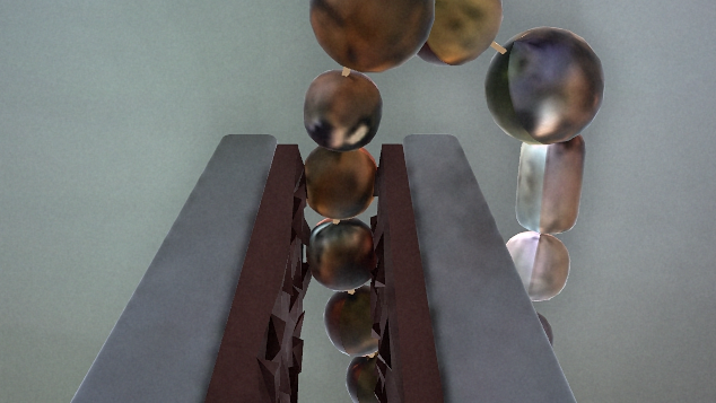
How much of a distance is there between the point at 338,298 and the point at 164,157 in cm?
2.6

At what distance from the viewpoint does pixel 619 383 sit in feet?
0.322

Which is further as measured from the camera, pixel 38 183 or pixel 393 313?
pixel 38 183

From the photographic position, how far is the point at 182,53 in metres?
0.079

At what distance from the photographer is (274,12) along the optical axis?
0.077 metres

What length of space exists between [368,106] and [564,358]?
5.0 centimetres

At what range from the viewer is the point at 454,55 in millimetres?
66

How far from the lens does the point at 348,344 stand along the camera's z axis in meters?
0.076

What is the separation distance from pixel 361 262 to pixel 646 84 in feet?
0.124

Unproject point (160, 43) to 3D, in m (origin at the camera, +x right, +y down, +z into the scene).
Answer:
(-0.021, -0.017, 0.079)

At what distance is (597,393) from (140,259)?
6.3cm

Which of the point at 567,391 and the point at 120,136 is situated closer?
the point at 567,391

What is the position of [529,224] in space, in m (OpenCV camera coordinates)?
(0.018, 0.002, 0.077)

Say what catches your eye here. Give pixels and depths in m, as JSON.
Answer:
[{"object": "brown bead bracelet", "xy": [541, 89], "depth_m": 0.069}]

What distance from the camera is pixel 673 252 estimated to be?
0.090 m

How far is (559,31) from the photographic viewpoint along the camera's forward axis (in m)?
0.071

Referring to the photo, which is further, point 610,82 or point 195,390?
point 610,82

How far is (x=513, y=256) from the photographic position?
0.077 m
